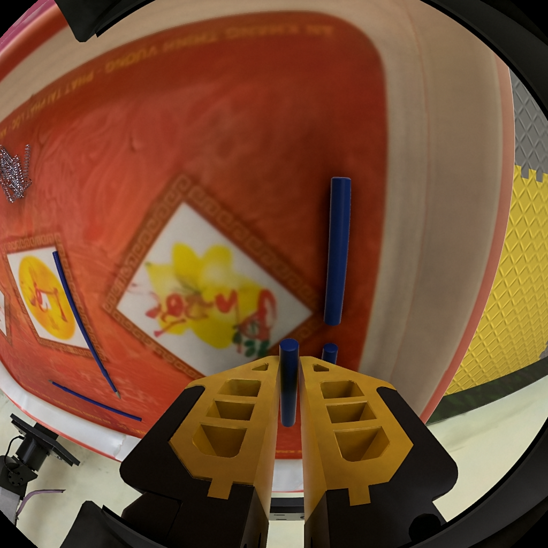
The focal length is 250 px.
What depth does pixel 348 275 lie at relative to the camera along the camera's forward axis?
0.300 feet

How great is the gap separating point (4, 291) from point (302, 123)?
229mm

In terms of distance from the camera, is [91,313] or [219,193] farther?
[91,313]

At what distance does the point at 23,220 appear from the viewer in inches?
3.41

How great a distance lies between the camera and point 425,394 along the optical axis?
9.1 cm

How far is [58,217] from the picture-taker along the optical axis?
8.6 cm

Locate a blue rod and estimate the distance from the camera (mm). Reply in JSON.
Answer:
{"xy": [287, 416], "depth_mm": 99}

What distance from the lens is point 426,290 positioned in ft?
0.273

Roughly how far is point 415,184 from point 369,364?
0.276 ft

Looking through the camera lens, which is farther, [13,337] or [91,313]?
[13,337]

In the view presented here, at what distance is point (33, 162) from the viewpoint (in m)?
0.074

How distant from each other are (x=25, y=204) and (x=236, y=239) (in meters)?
0.124

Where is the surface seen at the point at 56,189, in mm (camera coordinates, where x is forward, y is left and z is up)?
(80, 101, 40)

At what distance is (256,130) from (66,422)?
0.311m

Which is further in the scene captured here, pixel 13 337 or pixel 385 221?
pixel 13 337

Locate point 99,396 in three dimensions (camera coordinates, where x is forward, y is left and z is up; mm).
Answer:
(143, 135, -95)

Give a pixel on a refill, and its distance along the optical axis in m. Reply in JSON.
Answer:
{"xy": [94, 352], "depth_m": 0.118}

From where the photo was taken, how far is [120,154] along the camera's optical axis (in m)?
0.075

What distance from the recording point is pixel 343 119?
6.9 centimetres
